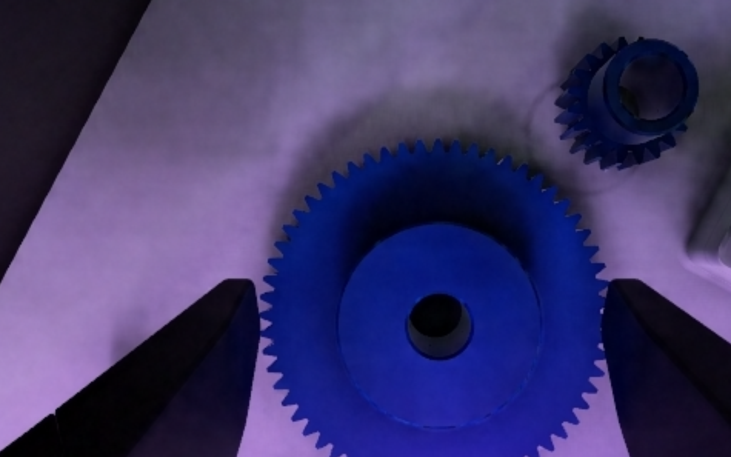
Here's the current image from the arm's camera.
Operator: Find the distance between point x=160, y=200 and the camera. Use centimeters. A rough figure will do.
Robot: 13 cm.
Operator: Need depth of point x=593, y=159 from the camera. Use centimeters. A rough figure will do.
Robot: 12 cm.
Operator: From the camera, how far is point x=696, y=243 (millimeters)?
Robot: 119 mm.
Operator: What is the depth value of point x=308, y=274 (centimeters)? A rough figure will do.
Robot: 12 cm.
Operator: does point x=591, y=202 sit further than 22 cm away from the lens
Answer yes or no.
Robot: No.
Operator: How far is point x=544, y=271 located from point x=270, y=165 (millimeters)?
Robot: 55 mm.
